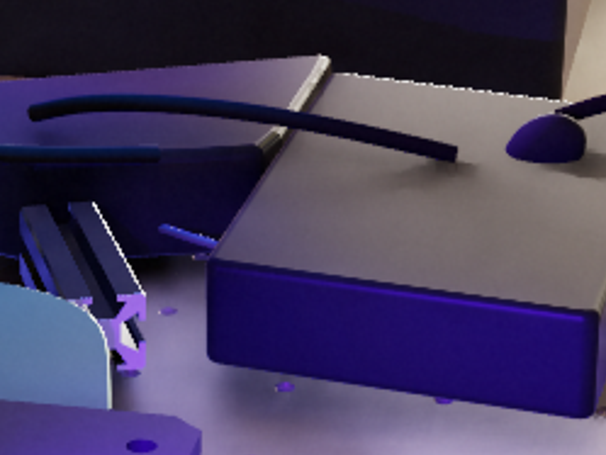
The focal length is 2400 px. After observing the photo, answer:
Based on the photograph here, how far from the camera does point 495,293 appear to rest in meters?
0.57

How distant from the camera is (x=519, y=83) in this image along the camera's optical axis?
825mm

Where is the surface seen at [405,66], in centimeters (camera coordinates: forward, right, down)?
(83.0, 3.5, -5.6)

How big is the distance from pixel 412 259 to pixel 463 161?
0.245 ft

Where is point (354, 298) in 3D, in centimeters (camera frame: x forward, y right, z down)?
(57.8, 1.2, 1.7)

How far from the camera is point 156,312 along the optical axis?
64.5 centimetres

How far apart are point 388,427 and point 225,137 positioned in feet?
0.39

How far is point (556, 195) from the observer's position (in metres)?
0.64

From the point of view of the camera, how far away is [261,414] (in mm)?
588

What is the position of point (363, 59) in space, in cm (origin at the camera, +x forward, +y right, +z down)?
(83.2, 2.1, -5.8)

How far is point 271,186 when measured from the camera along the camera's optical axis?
63.7 cm

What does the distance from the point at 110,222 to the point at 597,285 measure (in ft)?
0.48

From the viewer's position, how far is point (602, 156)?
66.5 cm

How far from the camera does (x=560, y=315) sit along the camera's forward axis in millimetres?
563

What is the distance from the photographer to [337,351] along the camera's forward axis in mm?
585
